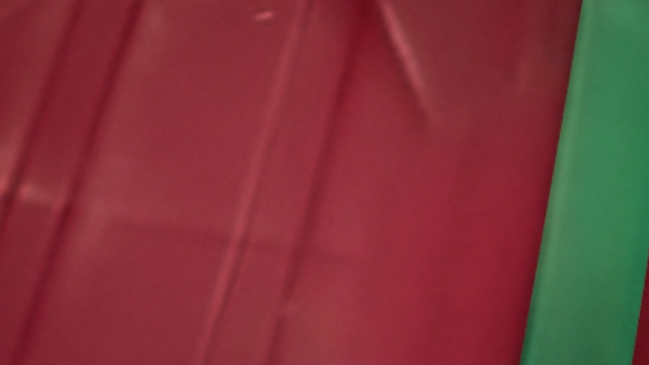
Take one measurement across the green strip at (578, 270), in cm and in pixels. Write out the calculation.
True span ≈ 1.7 cm
Opposite edges: (537, 264), (644, 282)
Span in pixels = √((644 - 537)² + (282 - 264)²) = 109 px
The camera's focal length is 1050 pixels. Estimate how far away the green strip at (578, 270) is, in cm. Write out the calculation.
Depth = focal length × true span / span in pixels = 1050 × 1.7 / 109 = 16.4 cm
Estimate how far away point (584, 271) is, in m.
0.165
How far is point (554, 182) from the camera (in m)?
0.169
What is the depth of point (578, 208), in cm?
16.8
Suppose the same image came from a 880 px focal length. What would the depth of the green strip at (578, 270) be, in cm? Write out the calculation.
Depth = focal length × true span / span in pixels = 880 × 1.7 / 109 = 13.7 cm
